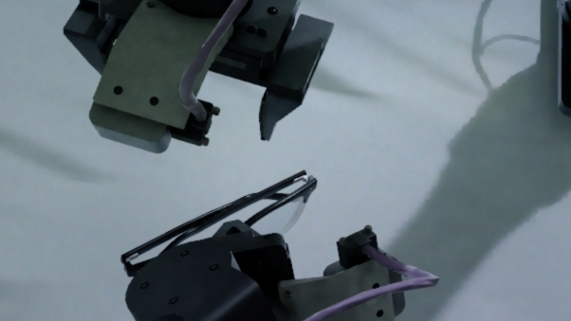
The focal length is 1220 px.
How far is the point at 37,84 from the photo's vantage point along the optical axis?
962 mm

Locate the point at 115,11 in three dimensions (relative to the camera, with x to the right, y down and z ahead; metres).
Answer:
(-0.093, -0.082, 0.671)

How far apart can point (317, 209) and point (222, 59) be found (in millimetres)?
286

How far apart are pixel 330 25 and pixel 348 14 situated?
30.6 cm

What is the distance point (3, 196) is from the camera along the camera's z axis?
915 mm

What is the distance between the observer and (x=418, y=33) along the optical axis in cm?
101.7

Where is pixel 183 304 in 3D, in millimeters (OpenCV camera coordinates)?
(-48, 68, 574)

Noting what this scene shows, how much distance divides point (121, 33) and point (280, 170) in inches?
12.47

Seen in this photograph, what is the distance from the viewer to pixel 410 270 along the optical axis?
67.8 centimetres

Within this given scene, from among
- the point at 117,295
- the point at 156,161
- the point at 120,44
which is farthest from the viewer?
the point at 156,161

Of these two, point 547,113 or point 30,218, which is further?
point 547,113

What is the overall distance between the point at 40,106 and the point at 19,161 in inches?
1.93

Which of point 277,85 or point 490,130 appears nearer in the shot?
point 277,85

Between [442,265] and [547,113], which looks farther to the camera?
[547,113]

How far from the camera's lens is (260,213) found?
0.80 meters

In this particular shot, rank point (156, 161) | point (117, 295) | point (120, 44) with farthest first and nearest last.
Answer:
1. point (156, 161)
2. point (117, 295)
3. point (120, 44)

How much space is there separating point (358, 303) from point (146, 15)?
0.20 m

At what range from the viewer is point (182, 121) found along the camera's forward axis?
637 millimetres

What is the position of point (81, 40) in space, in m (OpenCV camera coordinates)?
(-0.116, -0.068, 0.694)

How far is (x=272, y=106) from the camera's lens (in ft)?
2.27

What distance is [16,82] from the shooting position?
3.152 ft

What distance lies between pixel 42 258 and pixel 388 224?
0.852ft

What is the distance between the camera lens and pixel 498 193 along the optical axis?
0.95 m
